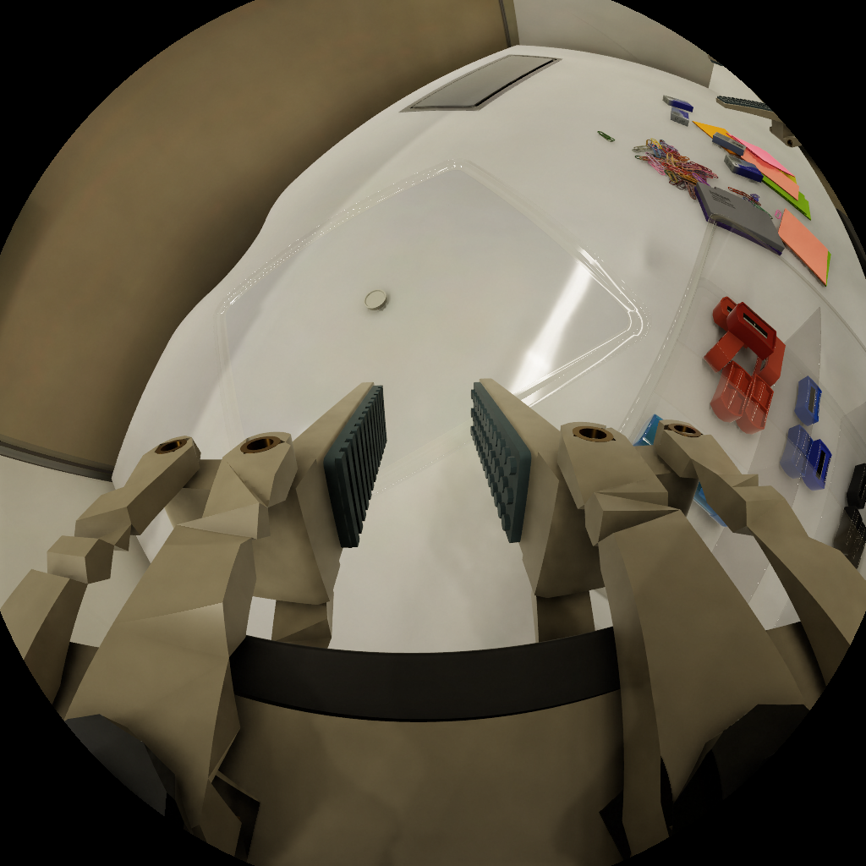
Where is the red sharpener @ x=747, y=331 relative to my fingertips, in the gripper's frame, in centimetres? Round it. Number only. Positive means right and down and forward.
[+19, -4, +3]

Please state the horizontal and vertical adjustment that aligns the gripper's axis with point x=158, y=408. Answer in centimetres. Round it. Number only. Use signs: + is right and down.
[-30, +4]

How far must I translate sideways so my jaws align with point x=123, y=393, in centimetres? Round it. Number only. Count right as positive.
-39

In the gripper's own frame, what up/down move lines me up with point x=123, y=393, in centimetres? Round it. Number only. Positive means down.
+2

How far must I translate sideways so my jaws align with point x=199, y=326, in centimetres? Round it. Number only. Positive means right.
-26

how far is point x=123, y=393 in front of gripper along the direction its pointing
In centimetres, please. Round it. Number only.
19

